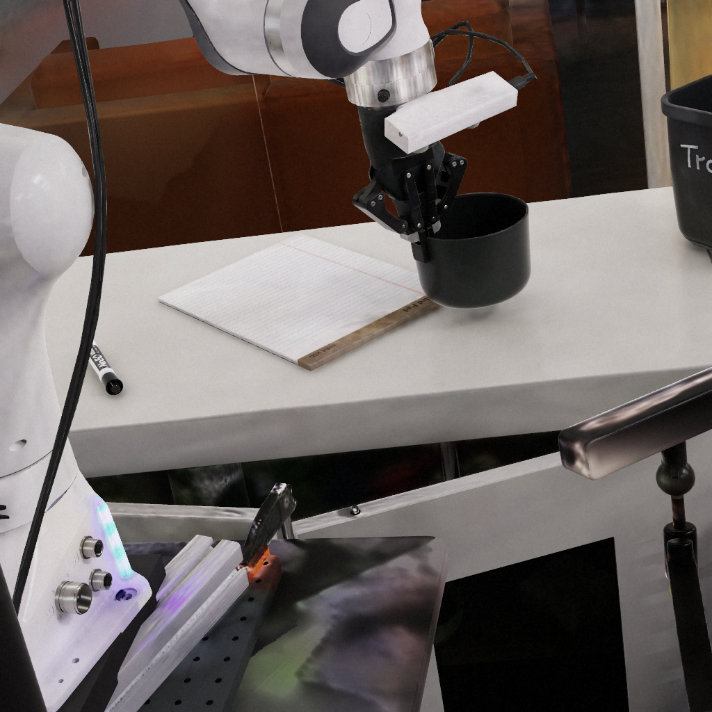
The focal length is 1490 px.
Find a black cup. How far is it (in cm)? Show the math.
Position in the image: (470, 259)
Edge pixels: (429, 250), (530, 250)
Size in the image = 530 − 429 = 101 px
Actual size ≈ 11.0 cm
Depth = focal length × actual size / size in the image = 1490 × 11.0 / 101 = 162.3 cm
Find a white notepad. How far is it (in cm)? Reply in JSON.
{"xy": [361, 302], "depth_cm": 165.0}
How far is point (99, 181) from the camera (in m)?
0.987
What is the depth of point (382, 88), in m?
1.407
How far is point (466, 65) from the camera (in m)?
1.497
